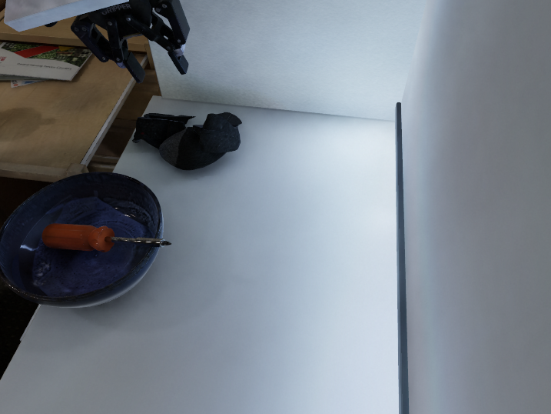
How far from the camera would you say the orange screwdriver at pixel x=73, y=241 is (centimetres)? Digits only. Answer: 53.2
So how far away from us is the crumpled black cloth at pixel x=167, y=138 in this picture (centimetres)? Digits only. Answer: 67.5
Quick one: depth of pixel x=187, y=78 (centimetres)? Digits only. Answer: 74.2
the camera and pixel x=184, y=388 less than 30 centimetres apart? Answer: no
